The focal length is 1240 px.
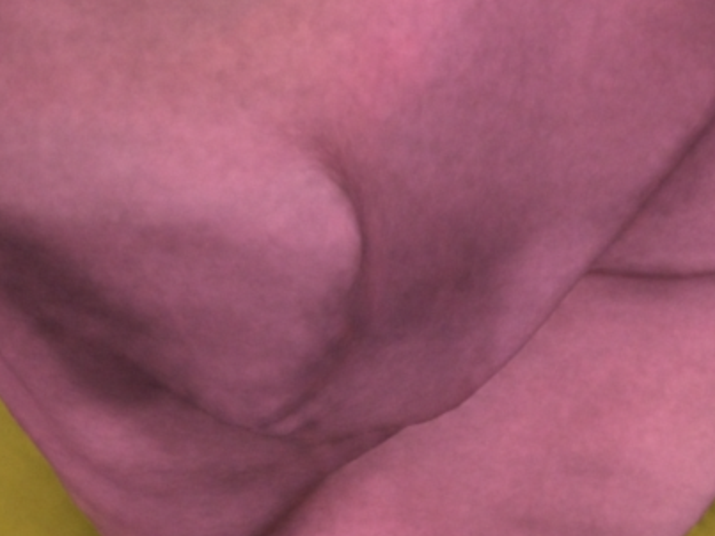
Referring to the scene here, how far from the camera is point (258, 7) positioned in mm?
129

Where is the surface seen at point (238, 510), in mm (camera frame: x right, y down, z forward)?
(-18, 36, 187)

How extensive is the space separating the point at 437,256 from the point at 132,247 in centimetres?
3.7

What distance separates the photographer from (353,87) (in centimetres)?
13.1

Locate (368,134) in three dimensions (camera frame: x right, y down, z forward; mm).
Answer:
(1, -14, 132)

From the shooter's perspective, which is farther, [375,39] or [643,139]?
[643,139]

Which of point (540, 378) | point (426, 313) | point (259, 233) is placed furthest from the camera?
point (540, 378)

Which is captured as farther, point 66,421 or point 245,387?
point 66,421

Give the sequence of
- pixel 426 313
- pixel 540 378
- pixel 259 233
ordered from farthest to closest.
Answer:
pixel 540 378, pixel 426 313, pixel 259 233

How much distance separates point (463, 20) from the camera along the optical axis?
0.136 meters

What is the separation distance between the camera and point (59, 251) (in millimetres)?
128

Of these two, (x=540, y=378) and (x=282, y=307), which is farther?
(x=540, y=378)

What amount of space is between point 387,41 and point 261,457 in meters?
0.063

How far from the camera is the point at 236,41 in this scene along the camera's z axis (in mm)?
128

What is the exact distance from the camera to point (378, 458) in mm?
213

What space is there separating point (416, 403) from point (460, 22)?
0.051 meters

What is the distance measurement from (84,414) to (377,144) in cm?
5.7

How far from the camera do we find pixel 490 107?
0.141 m

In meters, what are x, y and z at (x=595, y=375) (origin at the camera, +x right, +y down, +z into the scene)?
(0.040, 0.018, 0.208)

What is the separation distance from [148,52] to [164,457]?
0.200 ft

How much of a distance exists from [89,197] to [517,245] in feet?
0.179

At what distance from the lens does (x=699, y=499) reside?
0.698 ft

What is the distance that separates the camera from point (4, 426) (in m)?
0.229
